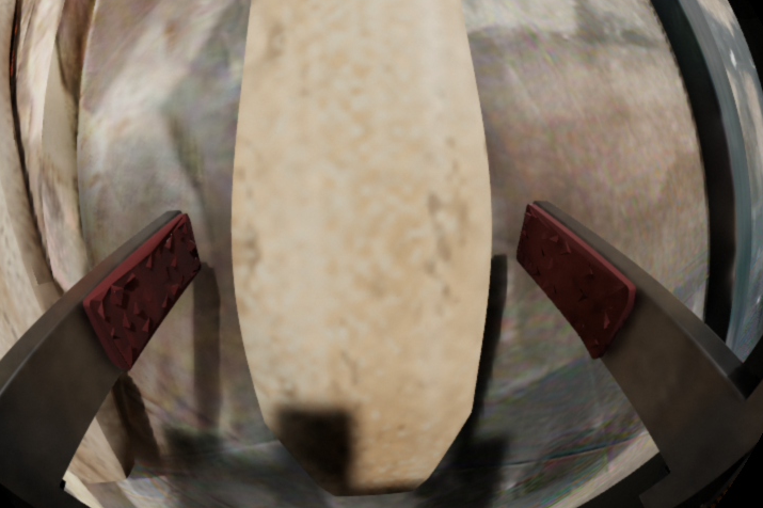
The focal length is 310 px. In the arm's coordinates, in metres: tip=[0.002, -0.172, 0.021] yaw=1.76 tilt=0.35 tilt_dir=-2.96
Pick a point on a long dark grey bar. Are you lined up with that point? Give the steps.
Long dark grey bar: pixel (712, 207)
Where the gripper would land: (357, 231)
Gap right in the image ≈ 0.197 m
Gap up in the image ≈ 0.007 m
Image right, in the arm's axes = (cos(yaw), sin(yaw)) = (cos(1.76), sin(1.76)) = (-0.188, 0.982)
Image up, in the arm's axes = (-sin(yaw), cos(yaw)) = (-0.982, -0.188)
Move = gap right · image right + gap up · image up = 0.197 · (-0.188, 0.982) + 0.007 · (-0.982, -0.188) = (-0.044, 0.192) m
New position = tip + move = (0.002, -0.172) + (-0.044, 0.192) = (-0.042, 0.020) m
Length of the move = √((-0.044)² + 0.192²) = 0.197 m
Lined up (within 0.02 m)? 0.197 ≥ 0.02, so no
